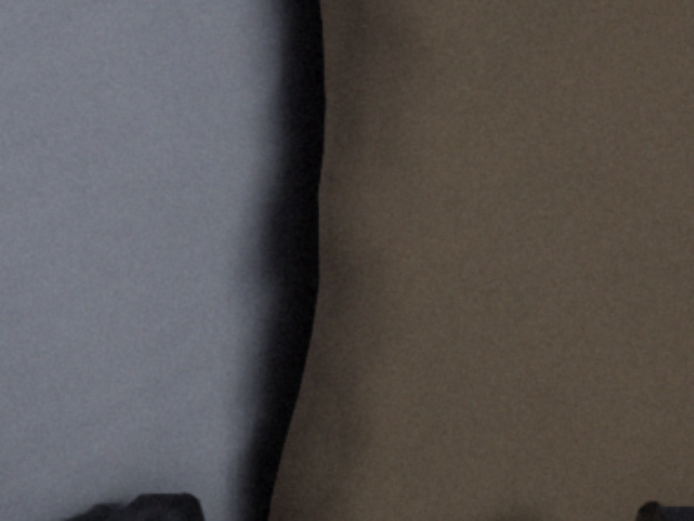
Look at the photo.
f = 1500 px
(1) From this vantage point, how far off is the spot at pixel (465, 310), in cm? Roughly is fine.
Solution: From the lens, the spot at pixel (465, 310) is about 15cm away.
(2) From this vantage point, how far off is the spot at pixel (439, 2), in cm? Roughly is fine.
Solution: From the lens, the spot at pixel (439, 2) is about 15cm away.
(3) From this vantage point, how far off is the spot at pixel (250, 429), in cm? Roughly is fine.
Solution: From the lens, the spot at pixel (250, 429) is about 16cm away.
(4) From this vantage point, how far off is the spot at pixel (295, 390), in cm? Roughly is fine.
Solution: From the lens, the spot at pixel (295, 390) is about 16cm away.
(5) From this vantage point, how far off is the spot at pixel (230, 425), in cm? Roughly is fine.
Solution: From the lens, the spot at pixel (230, 425) is about 16cm away.
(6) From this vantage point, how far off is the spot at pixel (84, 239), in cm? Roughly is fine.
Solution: From the lens, the spot at pixel (84, 239) is about 15cm away.
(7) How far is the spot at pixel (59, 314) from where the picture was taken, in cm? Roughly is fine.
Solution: The spot at pixel (59, 314) has a depth from the camera of 15cm.
